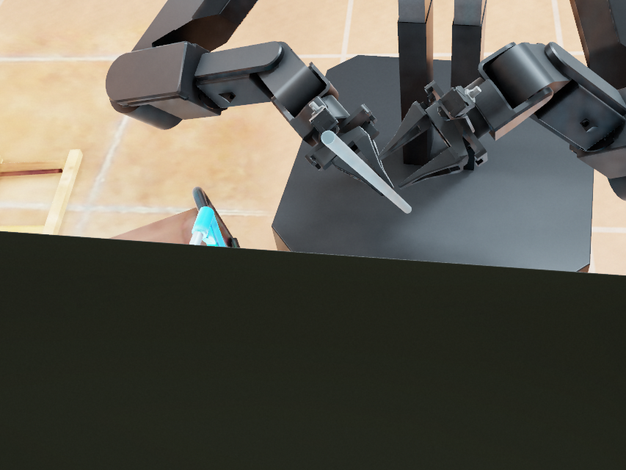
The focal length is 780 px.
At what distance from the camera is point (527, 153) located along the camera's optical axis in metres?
1.59

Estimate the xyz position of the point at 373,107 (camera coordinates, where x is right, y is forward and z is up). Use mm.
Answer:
(136, 1737, 283)

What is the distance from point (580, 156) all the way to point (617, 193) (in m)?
0.11

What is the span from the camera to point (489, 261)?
1436 mm

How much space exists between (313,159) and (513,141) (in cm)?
74.4

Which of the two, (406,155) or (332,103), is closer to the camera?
(332,103)

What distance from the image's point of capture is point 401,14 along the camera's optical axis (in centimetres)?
133.6

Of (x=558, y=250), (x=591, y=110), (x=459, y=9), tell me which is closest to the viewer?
(x=591, y=110)

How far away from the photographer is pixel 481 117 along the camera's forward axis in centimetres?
86.9

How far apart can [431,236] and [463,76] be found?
0.995 feet

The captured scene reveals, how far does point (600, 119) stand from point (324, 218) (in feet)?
2.25

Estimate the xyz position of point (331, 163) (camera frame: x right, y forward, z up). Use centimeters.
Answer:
(2.4, 100.7, 9.2)

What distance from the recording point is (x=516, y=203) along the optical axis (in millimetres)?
1516

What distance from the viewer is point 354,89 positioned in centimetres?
178.3

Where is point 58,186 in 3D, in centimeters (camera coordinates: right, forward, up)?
(-65.7, 201.0, 12.4)

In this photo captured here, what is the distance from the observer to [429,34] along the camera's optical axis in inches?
54.98

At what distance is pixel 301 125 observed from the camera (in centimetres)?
101.0

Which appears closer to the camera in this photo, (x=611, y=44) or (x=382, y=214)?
(x=611, y=44)

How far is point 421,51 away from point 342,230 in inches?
14.64

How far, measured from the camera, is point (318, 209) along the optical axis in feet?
5.14

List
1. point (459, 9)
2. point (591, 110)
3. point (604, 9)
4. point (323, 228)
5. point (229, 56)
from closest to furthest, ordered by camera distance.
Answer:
point (591, 110) < point (604, 9) < point (229, 56) < point (459, 9) < point (323, 228)

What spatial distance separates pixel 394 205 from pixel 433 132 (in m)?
0.20

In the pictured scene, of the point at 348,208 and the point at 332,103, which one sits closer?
the point at 332,103
